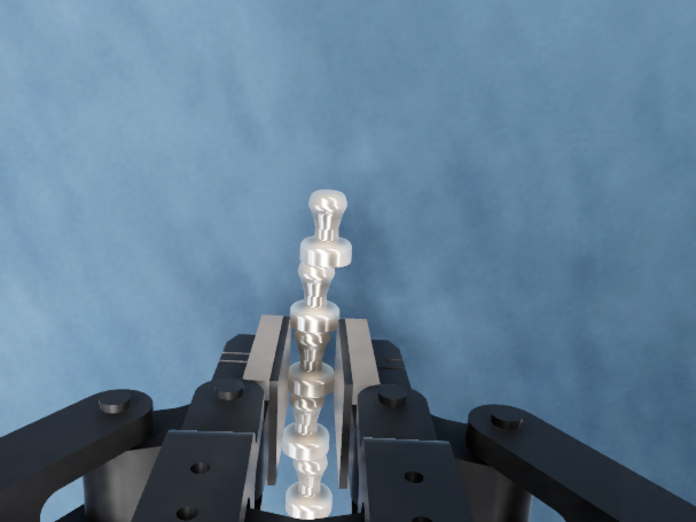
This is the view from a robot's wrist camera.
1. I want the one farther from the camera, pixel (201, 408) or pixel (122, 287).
Pixel (122, 287) sits farther back.
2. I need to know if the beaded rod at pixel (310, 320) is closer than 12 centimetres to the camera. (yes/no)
No.
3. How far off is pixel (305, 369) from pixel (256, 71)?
That's roughly 7.5 centimetres.
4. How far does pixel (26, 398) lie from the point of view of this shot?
19.2 centimetres.
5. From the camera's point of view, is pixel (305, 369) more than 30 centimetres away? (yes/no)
No.
